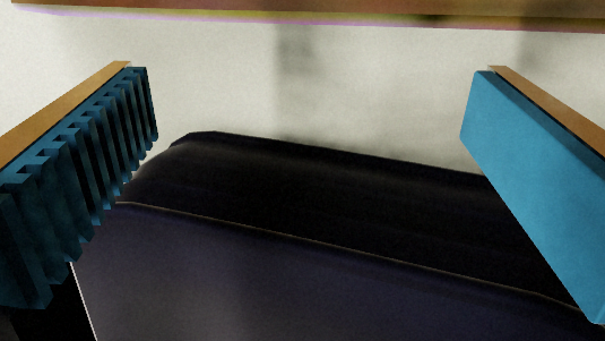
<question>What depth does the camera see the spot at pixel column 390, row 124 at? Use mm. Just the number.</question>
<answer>123</answer>
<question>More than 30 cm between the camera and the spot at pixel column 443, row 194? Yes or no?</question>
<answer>No.</answer>
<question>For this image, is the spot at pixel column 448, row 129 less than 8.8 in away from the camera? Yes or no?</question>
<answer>Yes.</answer>
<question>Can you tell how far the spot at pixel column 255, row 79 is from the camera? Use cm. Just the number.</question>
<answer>12.7</answer>
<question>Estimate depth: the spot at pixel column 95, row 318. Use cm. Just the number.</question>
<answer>12.1</answer>
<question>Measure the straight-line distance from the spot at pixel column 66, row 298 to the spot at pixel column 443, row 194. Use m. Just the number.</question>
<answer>0.138</answer>
